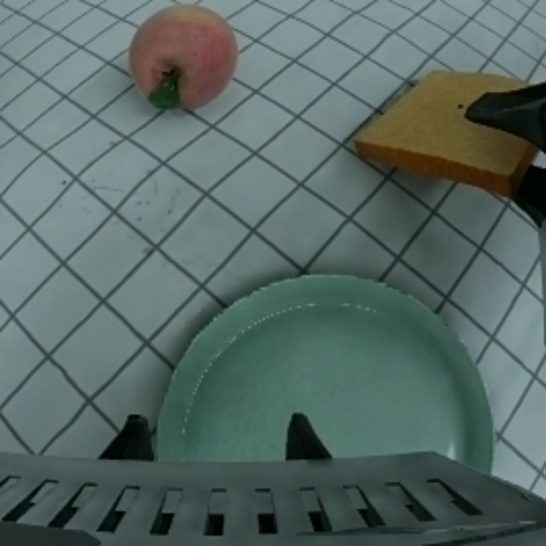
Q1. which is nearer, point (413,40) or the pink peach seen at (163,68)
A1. The pink peach seen at (163,68).

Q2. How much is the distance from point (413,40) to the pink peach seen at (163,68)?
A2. Approx. 9 in.

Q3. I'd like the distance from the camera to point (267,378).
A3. Approx. 10 in.

